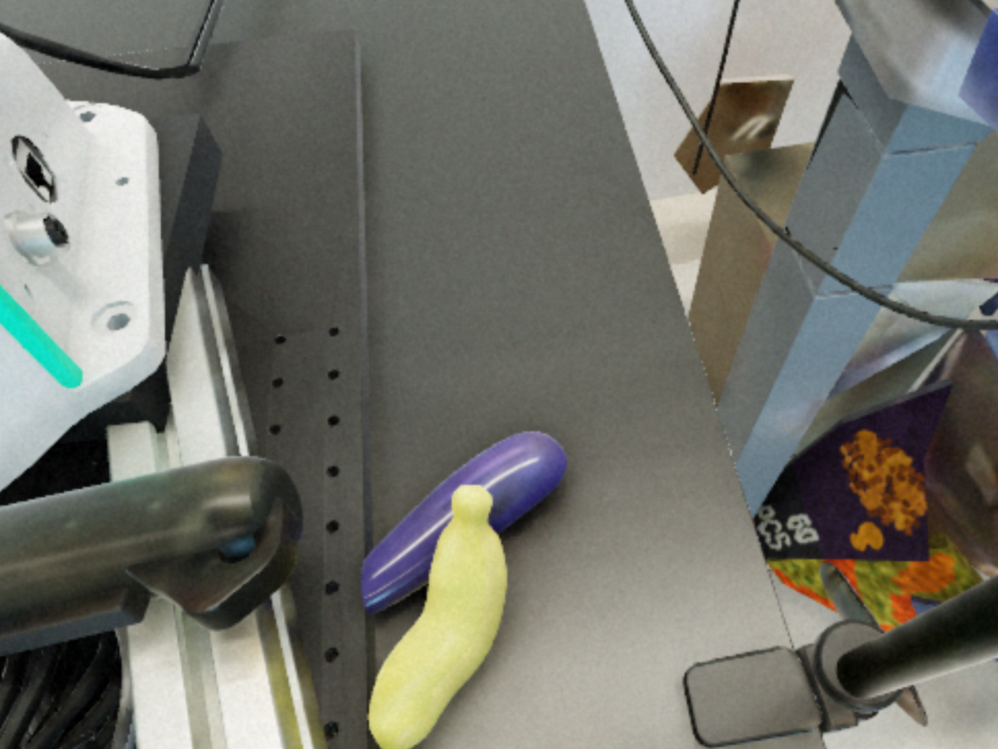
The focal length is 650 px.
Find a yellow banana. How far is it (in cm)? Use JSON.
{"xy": [398, 694], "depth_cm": 21.3}
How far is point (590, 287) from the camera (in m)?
0.340
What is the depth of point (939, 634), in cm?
16.4
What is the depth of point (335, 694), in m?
0.231
